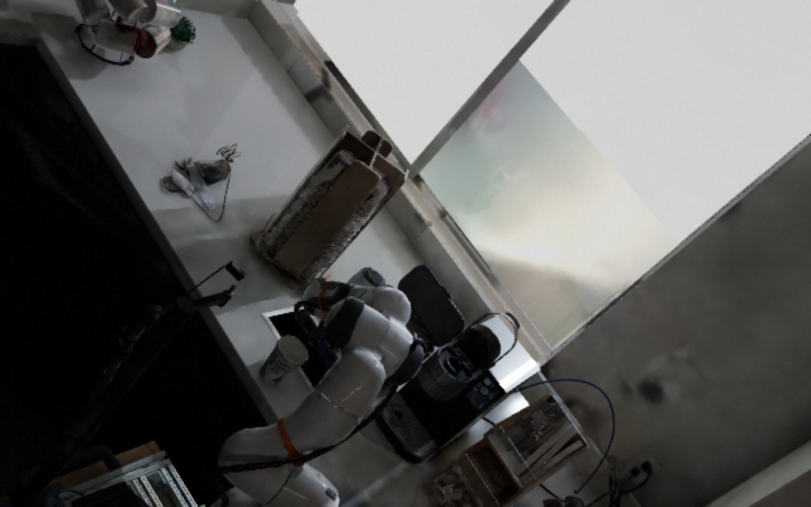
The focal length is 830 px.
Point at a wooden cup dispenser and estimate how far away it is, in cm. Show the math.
Position in the image: (363, 169)
Endpoints: (276, 272), (389, 142)
Size in pixels = sqrt((389 - 276)^2 + (272 - 142)^2) = 172 px
Actual size: about 51.3 cm
Distance from the camera = focal length * actual size / size in pixels = 830 * 51.3 / 172 = 247.6 cm
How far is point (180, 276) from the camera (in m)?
2.269
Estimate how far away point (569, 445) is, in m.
2.166
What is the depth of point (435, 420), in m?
2.349
